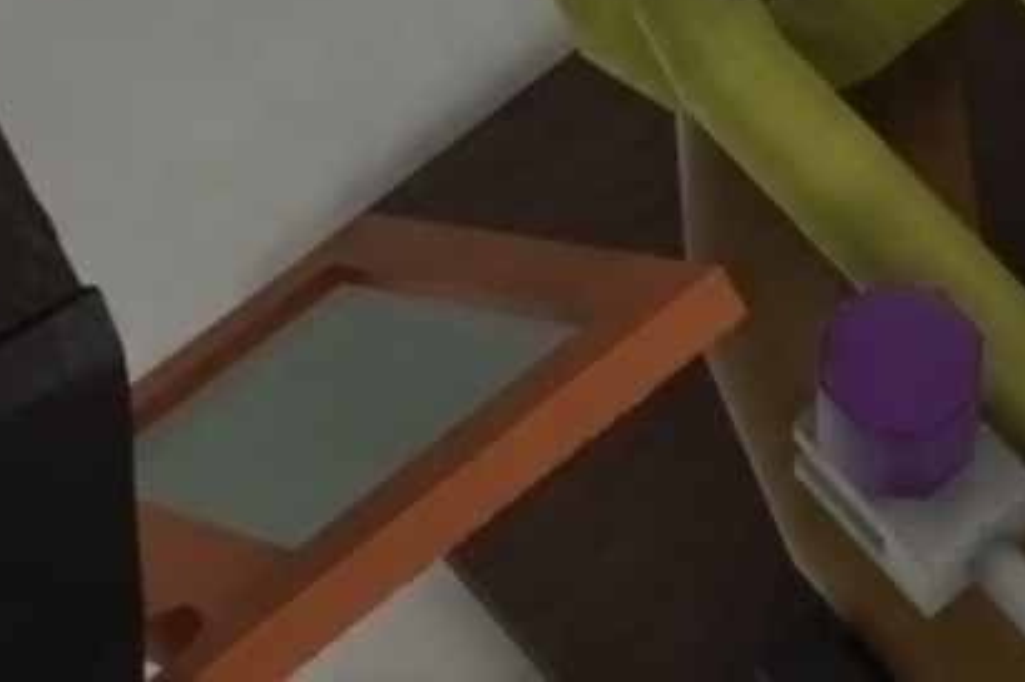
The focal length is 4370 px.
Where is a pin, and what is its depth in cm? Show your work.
Location: (931, 354)
Endpoints: (817, 384), (979, 396)
Span in the image = sqrt((979 - 817)**2 + (396 - 384)**2) = 162 px
Physical span ~ 1.5 cm
Distance from the camera = focal length * physical span / span in the image = 4370 * 1.5 / 162 = 40.5 cm
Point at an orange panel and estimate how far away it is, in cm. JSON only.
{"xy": [349, 452], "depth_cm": 36.0}
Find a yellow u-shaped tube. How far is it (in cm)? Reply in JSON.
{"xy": [785, 101], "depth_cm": 43.7}
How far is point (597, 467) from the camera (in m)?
0.570
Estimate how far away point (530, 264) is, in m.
0.373
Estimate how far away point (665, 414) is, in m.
0.573
